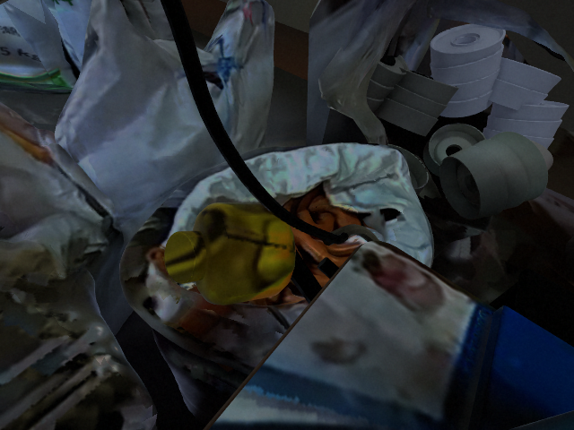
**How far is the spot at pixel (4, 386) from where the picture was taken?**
29.7 centimeters.

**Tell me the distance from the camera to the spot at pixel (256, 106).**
53.1 centimeters.

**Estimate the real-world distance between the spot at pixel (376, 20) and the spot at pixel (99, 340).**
72.2 centimeters.

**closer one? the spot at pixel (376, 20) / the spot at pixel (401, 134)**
The spot at pixel (376, 20).

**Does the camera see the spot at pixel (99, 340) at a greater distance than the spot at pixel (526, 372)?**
Yes.

